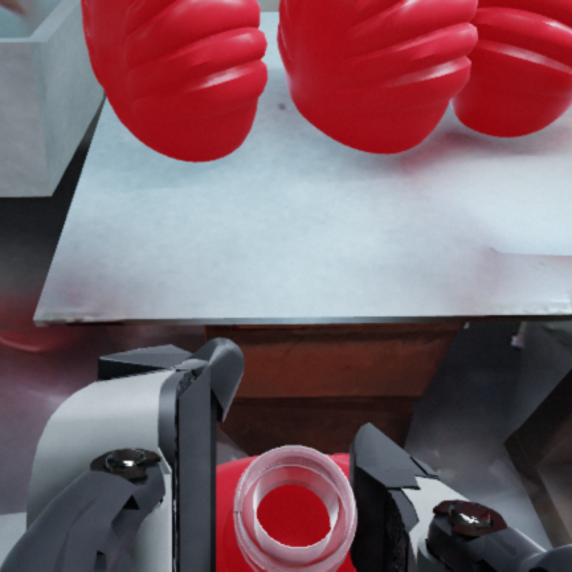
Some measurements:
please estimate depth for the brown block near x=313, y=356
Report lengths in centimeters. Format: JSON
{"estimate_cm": 24.8}

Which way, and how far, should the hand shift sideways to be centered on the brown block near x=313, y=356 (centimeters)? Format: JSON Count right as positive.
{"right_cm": 2.2}

